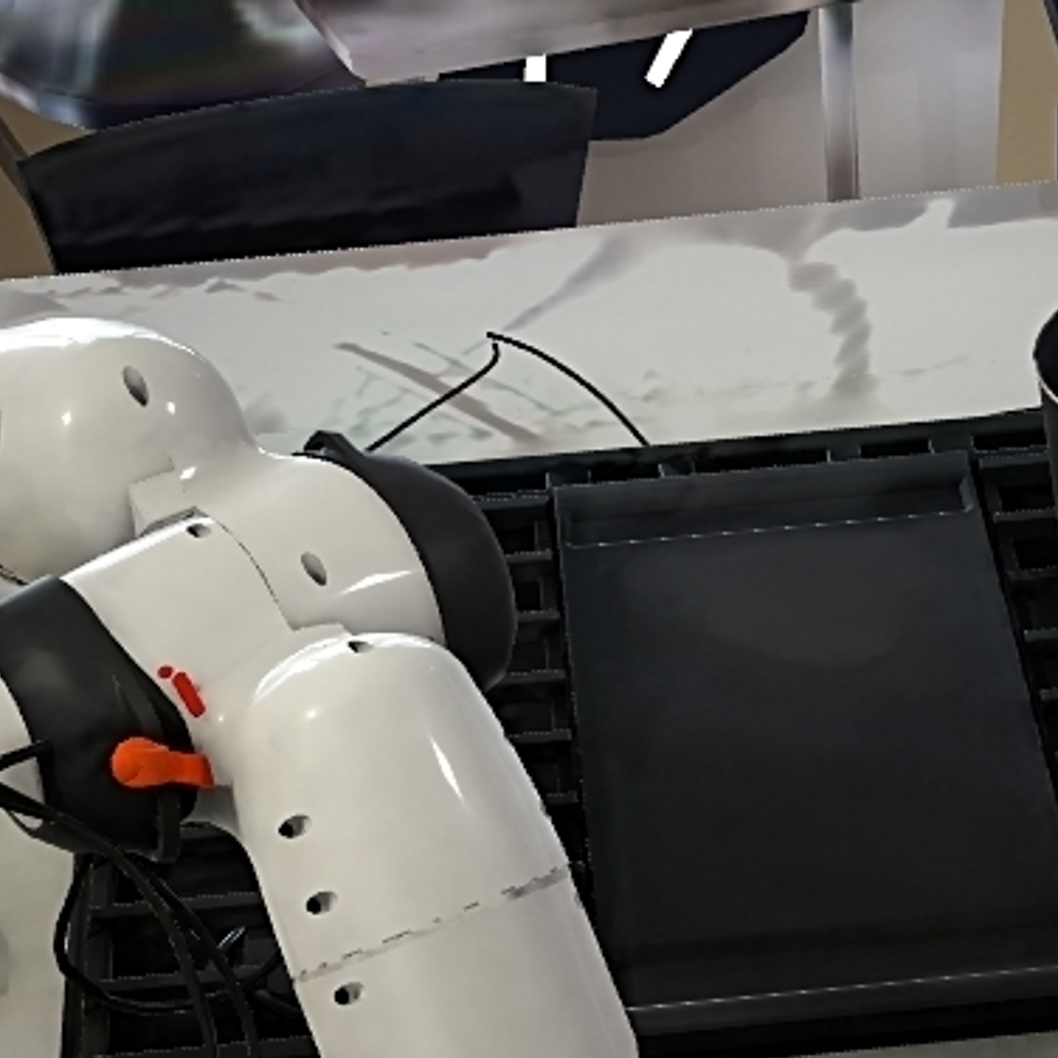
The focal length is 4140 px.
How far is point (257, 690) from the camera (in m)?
1.516
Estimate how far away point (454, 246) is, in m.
2.719
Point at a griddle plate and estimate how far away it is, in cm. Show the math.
Location: (890, 839)
Opposite edges: (579, 774), (1037, 728)
Size in pixels = √((1037 - 579)² + (774 - 728)²) = 460 px
True size ≈ 24.1 cm
Distance = focal length · true size / size in pixels = 4140 · 24.1 / 460 = 216.9 cm
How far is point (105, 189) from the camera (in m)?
2.769
